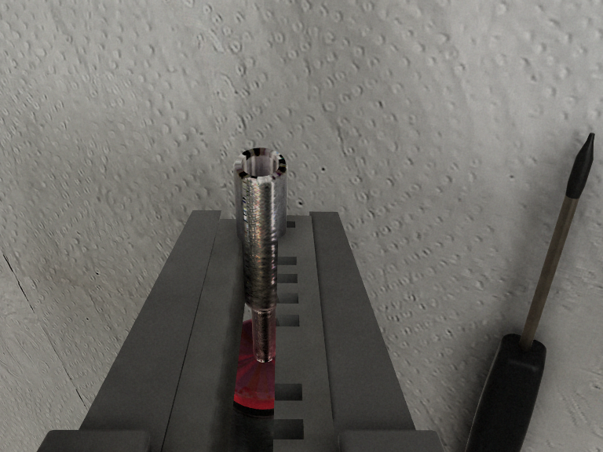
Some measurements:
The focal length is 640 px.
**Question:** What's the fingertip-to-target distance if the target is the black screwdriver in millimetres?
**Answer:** 57 millimetres

